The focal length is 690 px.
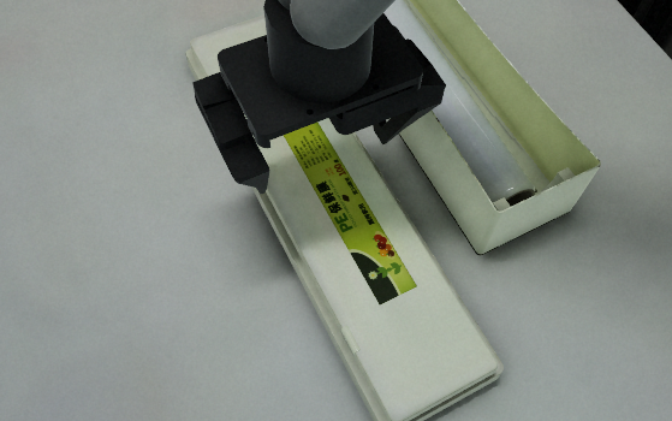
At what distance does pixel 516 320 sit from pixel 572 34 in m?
0.278

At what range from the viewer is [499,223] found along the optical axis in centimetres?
45.1

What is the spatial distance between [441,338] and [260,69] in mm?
199

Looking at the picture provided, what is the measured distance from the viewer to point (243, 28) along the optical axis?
0.561 meters

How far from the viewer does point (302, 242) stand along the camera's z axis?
0.468 metres

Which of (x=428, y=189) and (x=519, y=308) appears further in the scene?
(x=428, y=189)

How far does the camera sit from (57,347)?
461 millimetres

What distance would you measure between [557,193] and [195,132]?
276 millimetres

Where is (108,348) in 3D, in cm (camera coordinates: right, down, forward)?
(-14.7, 8.9, 46.1)

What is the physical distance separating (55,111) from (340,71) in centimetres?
29.8

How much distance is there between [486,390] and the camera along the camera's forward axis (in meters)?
0.449

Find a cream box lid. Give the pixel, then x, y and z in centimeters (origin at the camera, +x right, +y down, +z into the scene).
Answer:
(367, 320), at (2.0, 6.9, 44.2)

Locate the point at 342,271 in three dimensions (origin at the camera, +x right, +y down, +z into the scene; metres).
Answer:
(0.004, 0.040, 0.458)

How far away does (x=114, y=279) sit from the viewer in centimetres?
48.4

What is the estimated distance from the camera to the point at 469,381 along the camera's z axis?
0.424 metres

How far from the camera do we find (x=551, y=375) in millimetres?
454

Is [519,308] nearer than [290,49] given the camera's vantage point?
No

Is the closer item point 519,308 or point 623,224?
point 519,308
